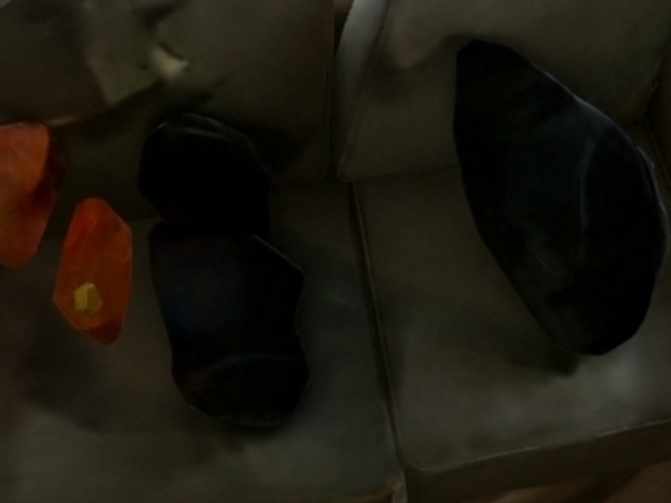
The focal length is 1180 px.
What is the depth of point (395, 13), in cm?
172.6
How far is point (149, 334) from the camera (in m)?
1.724
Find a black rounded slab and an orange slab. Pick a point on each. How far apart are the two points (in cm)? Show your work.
Black rounded slab: pixel (257, 370), depth ≈ 162.7 cm
Orange slab: pixel (103, 274), depth ≈ 160.8 cm
Offset across the image ≈ 24.6 cm
Depth offset = 162.7 - 160.8 = 1.9 cm
Total distance = √(offset across the image² + depth offset²) = √(24.6² + 1.9²) = 24.7 cm
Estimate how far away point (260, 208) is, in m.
1.745
